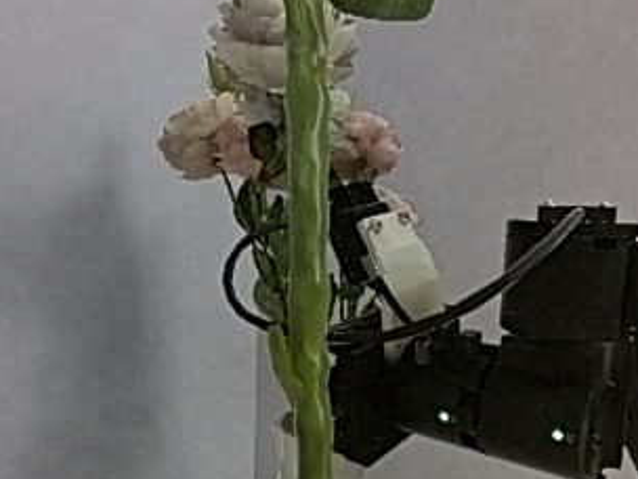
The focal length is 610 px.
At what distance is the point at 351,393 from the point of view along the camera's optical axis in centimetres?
30.3

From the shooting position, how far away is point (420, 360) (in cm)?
30.0

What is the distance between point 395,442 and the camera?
0.33 meters

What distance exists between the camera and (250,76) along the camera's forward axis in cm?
31.1

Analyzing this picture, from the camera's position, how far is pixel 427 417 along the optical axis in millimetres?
302

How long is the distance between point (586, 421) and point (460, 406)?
0.06m

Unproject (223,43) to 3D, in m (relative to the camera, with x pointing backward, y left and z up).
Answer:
(-0.295, 0.043, 0.088)

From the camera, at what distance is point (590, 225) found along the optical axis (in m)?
0.26

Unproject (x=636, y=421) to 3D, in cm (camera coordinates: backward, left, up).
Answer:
(-26.9, -14.6, -8.3)

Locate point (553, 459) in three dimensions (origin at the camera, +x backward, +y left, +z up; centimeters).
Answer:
(-26.0, -10.4, -9.7)

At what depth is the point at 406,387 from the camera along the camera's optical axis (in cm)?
31.0

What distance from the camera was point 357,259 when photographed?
329mm

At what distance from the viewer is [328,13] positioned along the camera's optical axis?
11.95 inches
